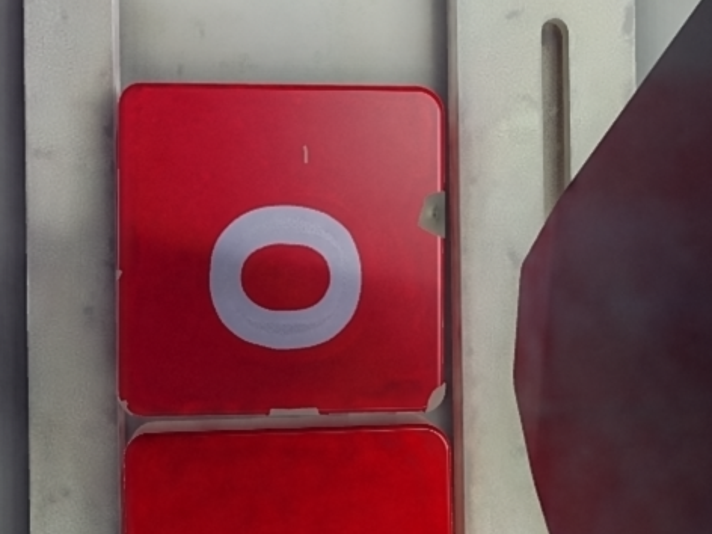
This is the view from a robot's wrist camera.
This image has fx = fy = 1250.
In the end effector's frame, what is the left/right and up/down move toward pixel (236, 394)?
0.1 inches left; 0.5 inches down
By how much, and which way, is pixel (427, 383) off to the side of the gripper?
0.6 inches right
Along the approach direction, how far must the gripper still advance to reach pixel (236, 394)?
About 0.3 inches
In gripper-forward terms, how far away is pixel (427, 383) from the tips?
About 0.4 inches
